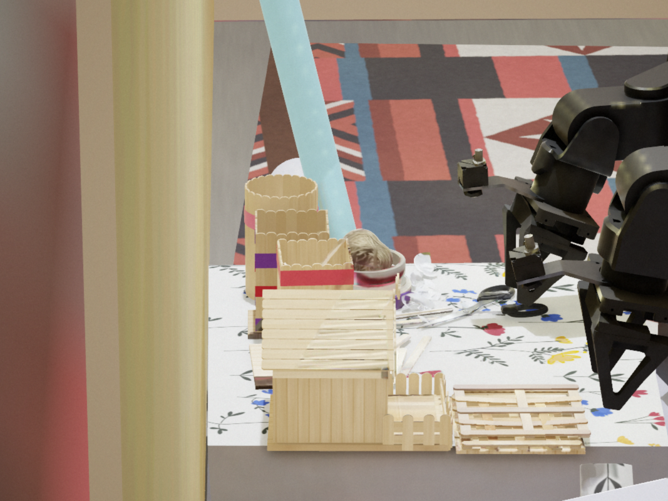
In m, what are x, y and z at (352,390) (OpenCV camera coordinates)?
(0.016, 0.121, 2.559)

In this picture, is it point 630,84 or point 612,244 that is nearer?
point 612,244

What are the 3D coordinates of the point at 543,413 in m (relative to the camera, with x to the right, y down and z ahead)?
(0.186, 0.145, 2.616)

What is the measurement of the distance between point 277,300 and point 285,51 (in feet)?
1.54

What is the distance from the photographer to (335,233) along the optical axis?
3.04 m

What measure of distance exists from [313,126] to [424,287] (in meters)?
0.21

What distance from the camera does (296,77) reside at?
2985mm

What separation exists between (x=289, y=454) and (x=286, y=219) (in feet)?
1.10

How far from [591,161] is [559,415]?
288mm

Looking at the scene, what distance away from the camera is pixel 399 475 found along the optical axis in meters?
2.60

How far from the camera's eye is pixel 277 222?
112.30 inches

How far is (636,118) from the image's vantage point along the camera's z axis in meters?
2.81

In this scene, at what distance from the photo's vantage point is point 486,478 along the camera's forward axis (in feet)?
8.52

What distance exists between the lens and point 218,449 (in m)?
2.59

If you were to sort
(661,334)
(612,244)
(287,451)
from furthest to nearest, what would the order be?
1. (661,334)
2. (287,451)
3. (612,244)

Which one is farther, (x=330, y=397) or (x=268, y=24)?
(x=268, y=24)

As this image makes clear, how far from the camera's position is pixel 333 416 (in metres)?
2.57
